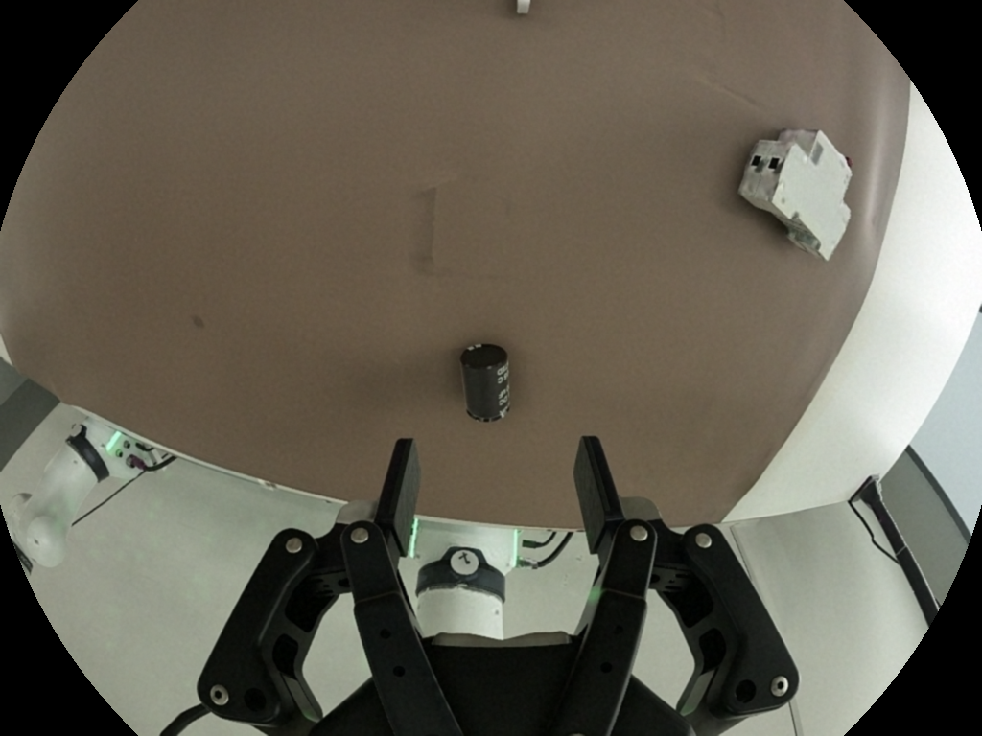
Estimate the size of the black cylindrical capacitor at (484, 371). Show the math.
Physical size ≈ 5.2 cm
Opposite edges: (483, 344), (486, 422)
Apparent size = √((486 - 483)² + (422 - 344)²) = 78 px
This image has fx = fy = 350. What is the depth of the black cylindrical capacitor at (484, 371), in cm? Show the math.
Depth = focal length × physical size / apparent size = 350 × 5.2 / 78 = 23.3 cm
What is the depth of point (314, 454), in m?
0.304
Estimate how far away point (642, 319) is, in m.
0.222
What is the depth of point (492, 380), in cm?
21.3
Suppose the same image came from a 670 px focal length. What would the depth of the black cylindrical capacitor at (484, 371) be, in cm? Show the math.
Depth = focal length × physical size / apparent size = 670 × 5.2 / 78 = 44.7 cm
